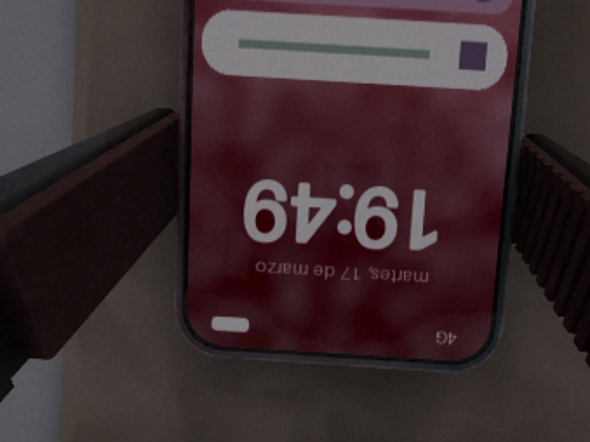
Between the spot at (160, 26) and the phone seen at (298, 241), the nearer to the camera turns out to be the phone seen at (298, 241).
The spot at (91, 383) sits 147 millimetres from the camera.
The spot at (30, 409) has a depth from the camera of 154 millimetres.
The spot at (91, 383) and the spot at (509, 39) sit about 155 millimetres from each other.
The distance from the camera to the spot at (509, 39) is 85 millimetres.
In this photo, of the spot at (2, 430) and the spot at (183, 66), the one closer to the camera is the spot at (183, 66).
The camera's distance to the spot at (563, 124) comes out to 125 millimetres.
